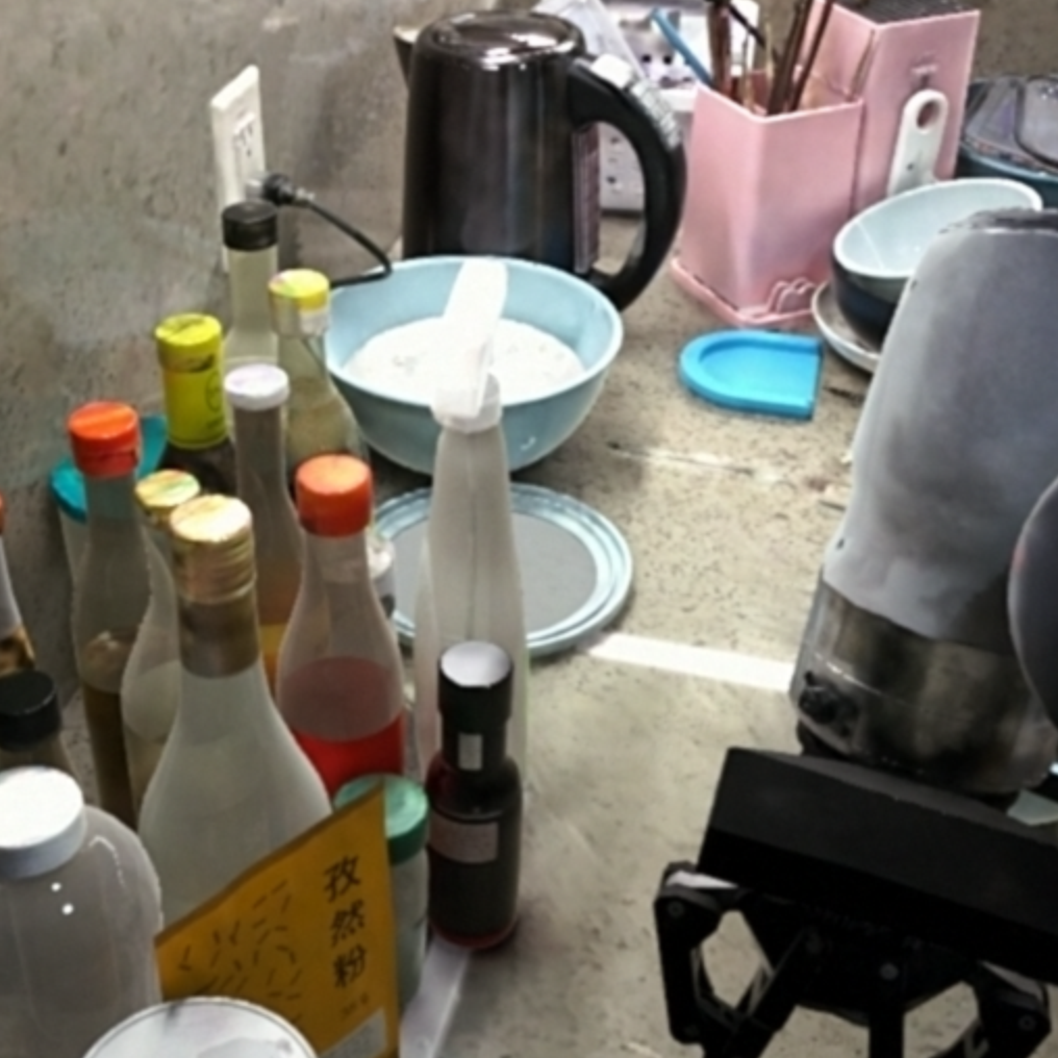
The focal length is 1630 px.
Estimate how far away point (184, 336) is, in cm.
74.4
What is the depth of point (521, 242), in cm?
119.4
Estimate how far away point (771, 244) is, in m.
1.284
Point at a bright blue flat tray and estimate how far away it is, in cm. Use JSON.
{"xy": [740, 378], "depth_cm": 123.2}
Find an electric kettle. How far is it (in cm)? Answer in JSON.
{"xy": [536, 130], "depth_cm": 115.6}
